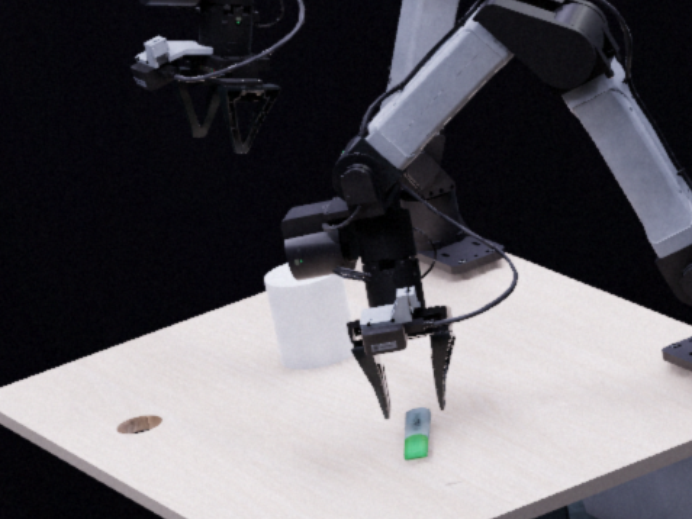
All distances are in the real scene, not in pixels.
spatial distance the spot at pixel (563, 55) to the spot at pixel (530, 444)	0.39 meters
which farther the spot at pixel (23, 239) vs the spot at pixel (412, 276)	the spot at pixel (23, 239)
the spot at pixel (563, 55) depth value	4.35 meters
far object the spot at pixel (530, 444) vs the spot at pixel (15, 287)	the spot at pixel (15, 287)
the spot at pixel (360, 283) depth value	4.98 meters
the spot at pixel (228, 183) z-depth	5.89 meters
